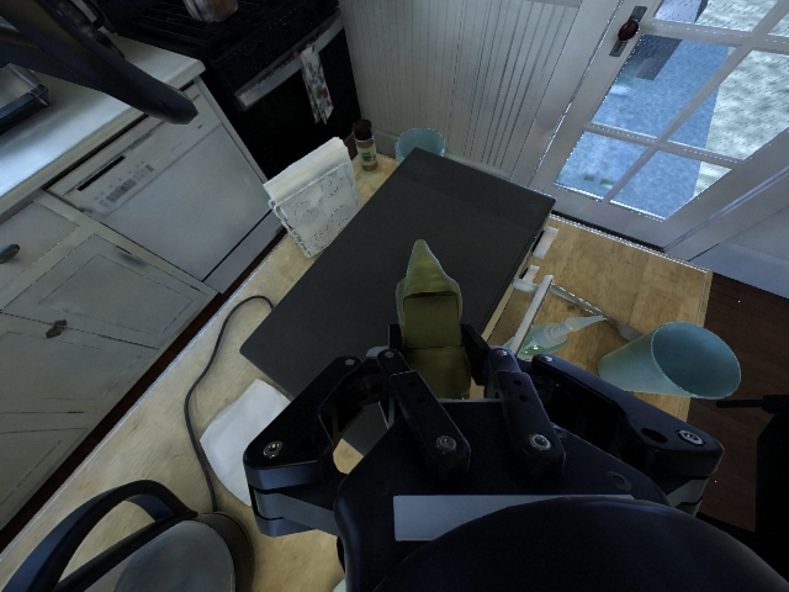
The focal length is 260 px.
How far is the white napkins at pixel x=318, y=204 from where the fingertips are?
around 386 mm
